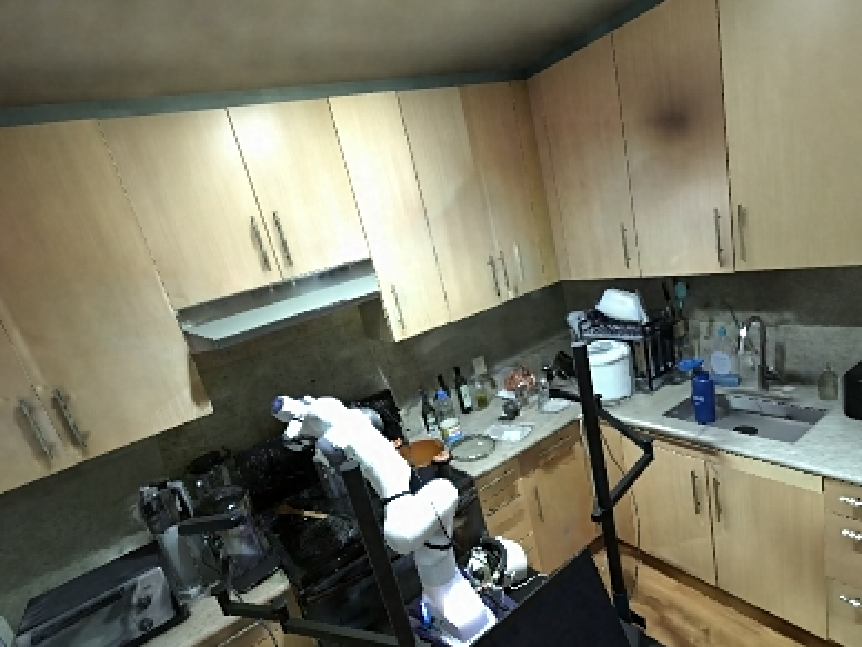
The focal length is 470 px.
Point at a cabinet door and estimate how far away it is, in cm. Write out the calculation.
Pixel: (292, 136)
Opposite edges: (253, 194), (346, 168)
Span in the image = √((346 − 253)² + (194 − 168)²) = 97 px
Real span ≈ 38.1 cm
Depth = focal length × real span ÷ span in the image = 470 × 38.1 ÷ 97 = 184.6 cm
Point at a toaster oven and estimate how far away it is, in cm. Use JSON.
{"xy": [123, 605], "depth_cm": 148.5}
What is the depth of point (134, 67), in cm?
150.8
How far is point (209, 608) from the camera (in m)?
1.595
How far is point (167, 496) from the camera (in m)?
1.645
